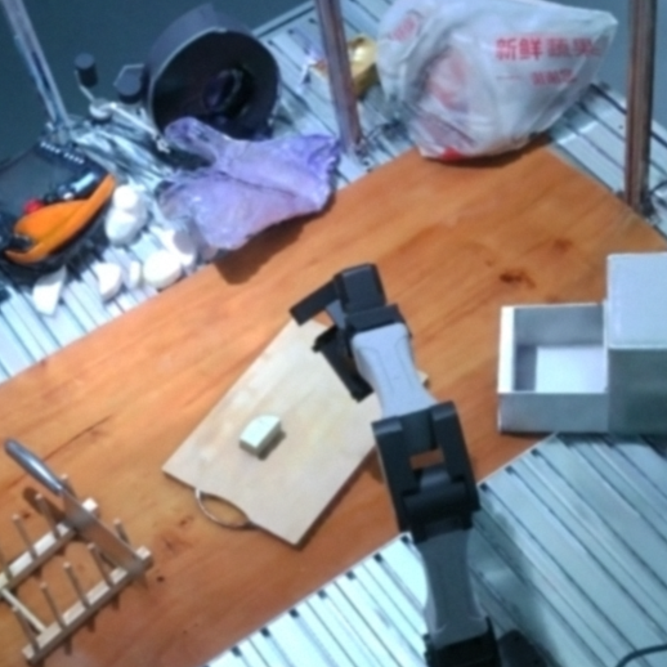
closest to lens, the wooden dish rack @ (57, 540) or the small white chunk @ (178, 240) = wooden dish rack
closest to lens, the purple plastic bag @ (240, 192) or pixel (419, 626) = pixel (419, 626)
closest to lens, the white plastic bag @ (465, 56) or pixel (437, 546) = pixel (437, 546)
